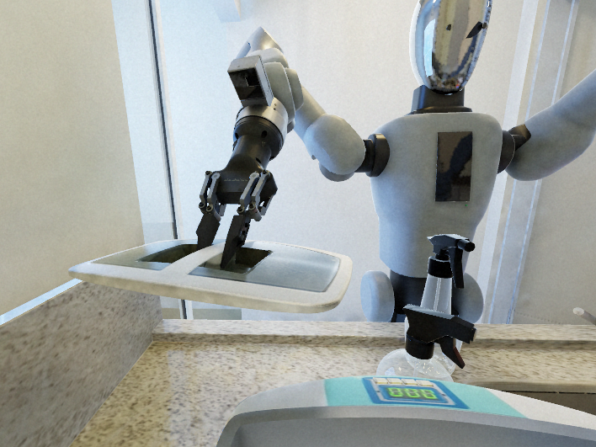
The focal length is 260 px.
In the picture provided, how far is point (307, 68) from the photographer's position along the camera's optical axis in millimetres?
1602

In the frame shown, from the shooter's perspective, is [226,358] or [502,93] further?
[502,93]

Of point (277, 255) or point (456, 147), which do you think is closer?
point (277, 255)

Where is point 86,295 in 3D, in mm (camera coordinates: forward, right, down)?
(318, -293, 98)

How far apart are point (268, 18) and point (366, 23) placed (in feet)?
1.871

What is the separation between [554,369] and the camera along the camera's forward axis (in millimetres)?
464

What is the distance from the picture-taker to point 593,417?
204mm

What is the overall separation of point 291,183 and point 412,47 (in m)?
1.165

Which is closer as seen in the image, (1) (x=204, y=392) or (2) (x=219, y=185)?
(2) (x=219, y=185)

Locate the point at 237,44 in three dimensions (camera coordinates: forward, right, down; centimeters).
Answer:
(155.5, -39.6, -108.0)

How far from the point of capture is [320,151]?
1.973ft

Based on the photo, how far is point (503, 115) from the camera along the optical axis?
1710 millimetres

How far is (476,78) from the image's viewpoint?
1661 mm

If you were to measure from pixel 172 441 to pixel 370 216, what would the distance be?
1651 millimetres

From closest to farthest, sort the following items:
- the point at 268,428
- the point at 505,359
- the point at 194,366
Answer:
the point at 268,428, the point at 194,366, the point at 505,359

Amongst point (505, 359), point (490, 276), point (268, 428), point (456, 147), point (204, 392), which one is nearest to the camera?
point (268, 428)

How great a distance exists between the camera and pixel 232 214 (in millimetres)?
1961

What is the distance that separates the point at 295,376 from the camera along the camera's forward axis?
0.416 m

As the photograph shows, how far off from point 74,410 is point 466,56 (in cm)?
87.6

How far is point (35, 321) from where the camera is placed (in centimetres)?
24.8

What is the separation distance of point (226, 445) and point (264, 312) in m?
1.854

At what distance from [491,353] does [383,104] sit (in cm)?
152.1

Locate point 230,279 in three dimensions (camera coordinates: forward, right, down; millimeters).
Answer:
(197, -57, 45)
